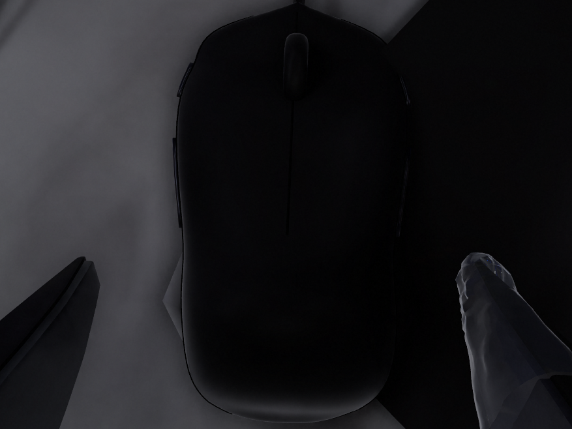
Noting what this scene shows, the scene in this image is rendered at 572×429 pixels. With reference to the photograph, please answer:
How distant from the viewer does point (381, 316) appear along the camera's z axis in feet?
0.356

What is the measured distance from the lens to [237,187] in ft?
0.368

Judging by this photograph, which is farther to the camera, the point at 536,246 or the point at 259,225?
the point at 536,246

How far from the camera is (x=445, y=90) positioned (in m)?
0.130

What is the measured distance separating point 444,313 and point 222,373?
0.222ft

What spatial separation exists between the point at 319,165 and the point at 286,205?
0.041 feet

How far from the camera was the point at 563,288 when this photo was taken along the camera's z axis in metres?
0.140

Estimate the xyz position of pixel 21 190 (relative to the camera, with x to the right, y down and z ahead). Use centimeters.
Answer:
(-8.3, -0.8, 14.7)

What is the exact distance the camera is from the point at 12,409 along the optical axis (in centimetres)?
7.9

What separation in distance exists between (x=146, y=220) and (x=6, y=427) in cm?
7.6

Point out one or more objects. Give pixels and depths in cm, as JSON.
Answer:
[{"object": "black mouse", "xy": [289, 92], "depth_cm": 11.5}]

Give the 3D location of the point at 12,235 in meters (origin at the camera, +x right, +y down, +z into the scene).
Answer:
(-0.086, 0.007, 0.147)

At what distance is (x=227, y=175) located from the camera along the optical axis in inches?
4.46

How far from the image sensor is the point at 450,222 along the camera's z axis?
5.26 inches

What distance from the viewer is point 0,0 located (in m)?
0.147

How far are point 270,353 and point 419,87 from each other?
0.082m

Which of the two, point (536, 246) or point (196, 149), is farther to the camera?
point (536, 246)

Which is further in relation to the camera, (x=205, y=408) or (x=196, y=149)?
(x=205, y=408)
